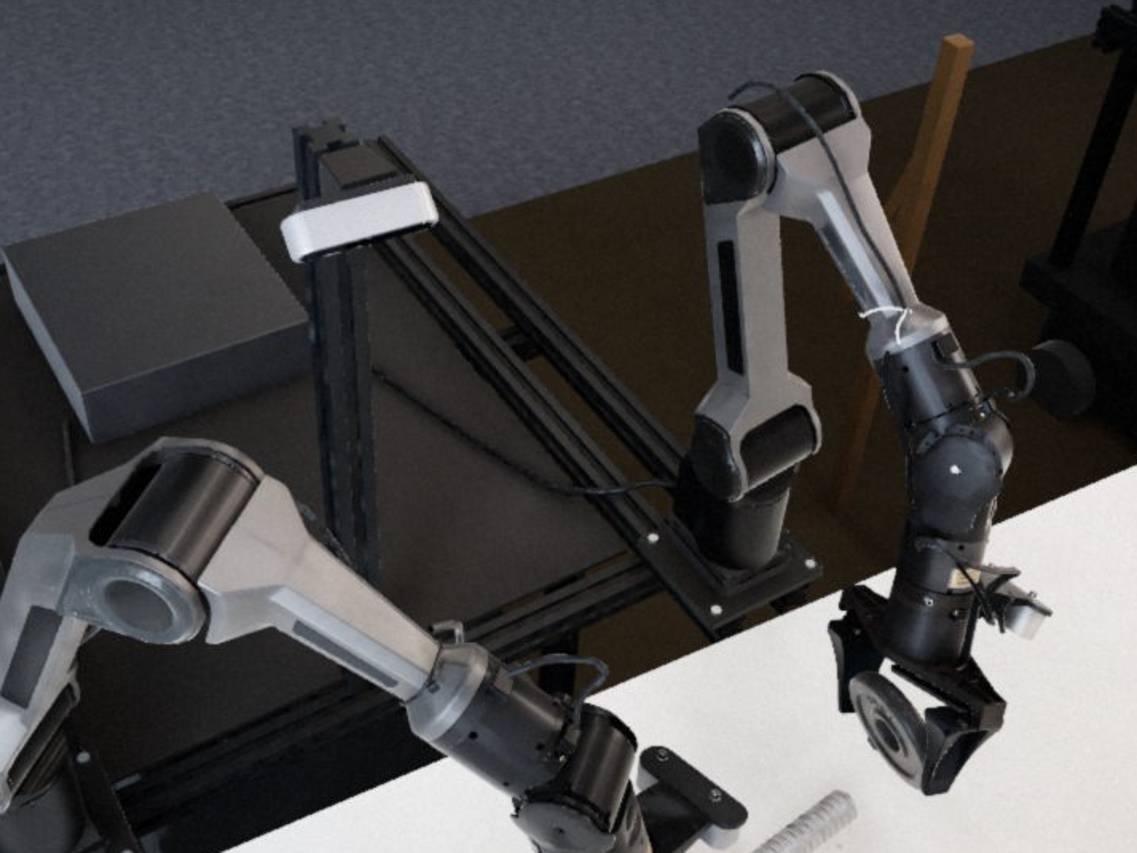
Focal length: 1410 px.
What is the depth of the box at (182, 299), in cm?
137.5
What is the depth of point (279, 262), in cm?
158.1
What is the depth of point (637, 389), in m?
2.53
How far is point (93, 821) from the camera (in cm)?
99.8
